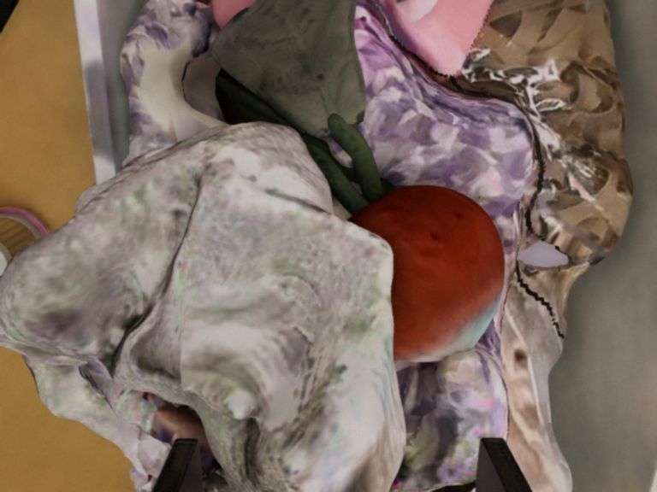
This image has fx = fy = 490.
Straight-line distance, pixel 446,339 to the grey white cloth at 252,243: 87 millimetres.
Of the grey white cloth at 252,243 and pixel 575,73, the camera is farther from pixel 575,73.
The actual distance between pixel 270,325 and pixel 442,288 is close to 68 millimetres.
Pixel 442,288 has a depth from the camera of 190 millimetres.
The extra depth of pixel 394,45 over pixel 446,339 is 36 millimetres.
